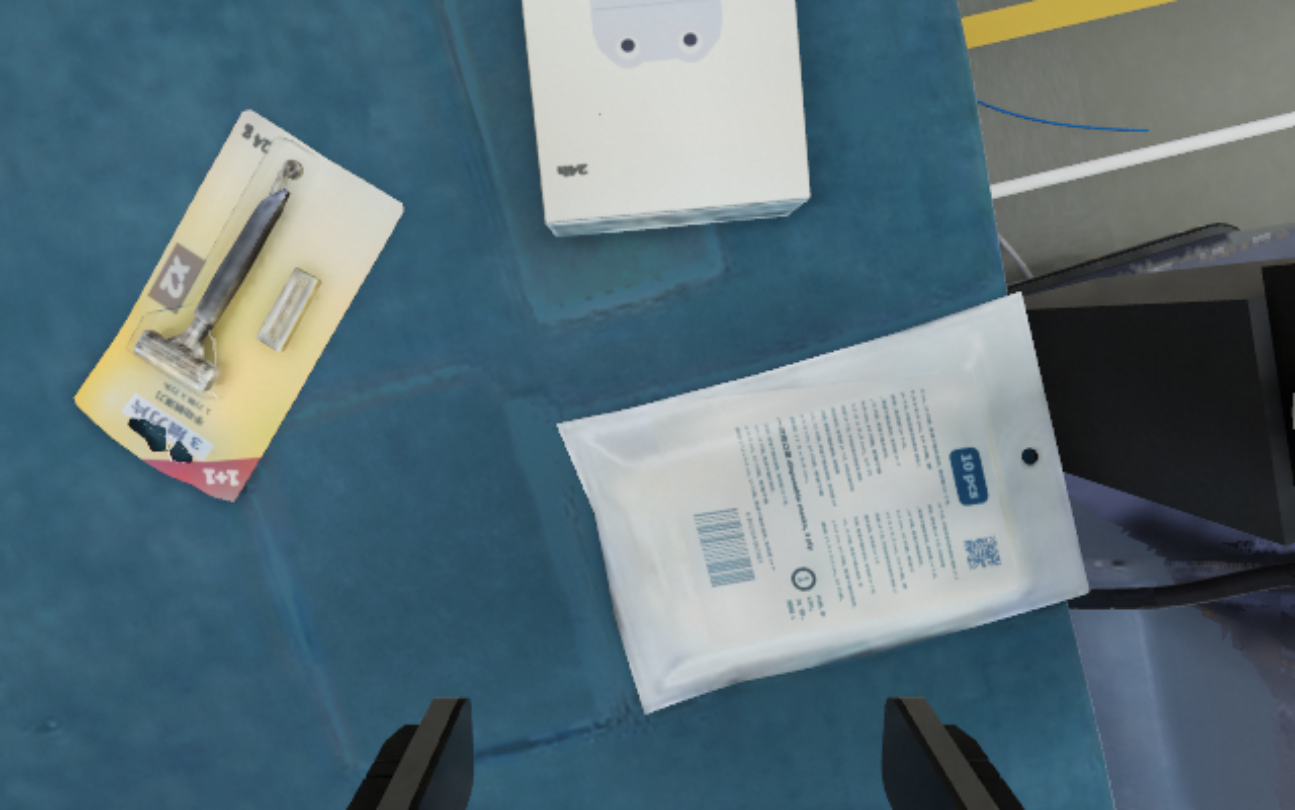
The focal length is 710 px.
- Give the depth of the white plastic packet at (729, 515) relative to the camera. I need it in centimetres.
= 37.6
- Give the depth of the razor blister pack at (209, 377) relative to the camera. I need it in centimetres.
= 35.4
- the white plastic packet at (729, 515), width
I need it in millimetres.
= 165
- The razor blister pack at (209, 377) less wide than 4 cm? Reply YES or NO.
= NO
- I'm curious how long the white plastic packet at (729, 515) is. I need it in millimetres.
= 250
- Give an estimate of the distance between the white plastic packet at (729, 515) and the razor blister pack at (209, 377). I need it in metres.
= 0.272
